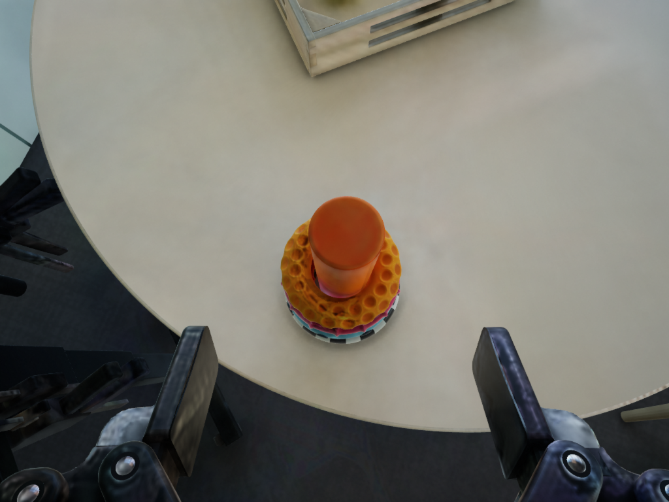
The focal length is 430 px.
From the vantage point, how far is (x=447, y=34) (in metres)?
0.47

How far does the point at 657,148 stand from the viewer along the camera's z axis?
438 millimetres

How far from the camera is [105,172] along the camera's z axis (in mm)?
434

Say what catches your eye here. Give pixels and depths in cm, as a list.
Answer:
- orange ring [315, 306]: 30.0 cm

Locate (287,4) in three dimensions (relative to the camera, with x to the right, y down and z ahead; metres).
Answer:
(-0.047, -0.245, 0.425)

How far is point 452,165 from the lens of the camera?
0.43m

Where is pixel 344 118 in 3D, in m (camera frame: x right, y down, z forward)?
(0.011, -0.138, 0.447)

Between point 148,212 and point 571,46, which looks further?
point 571,46

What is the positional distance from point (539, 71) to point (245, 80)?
315 mm

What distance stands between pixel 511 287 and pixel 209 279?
28.8 cm

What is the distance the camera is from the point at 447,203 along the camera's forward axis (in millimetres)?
425

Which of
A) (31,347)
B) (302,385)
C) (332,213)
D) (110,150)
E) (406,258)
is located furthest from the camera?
(31,347)

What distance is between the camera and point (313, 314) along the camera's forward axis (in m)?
0.30

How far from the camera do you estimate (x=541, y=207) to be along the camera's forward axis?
1.391 ft

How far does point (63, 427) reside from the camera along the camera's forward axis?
437 millimetres

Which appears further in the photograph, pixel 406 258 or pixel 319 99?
pixel 319 99

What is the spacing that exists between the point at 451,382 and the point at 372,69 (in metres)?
0.33

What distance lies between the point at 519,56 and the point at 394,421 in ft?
1.31
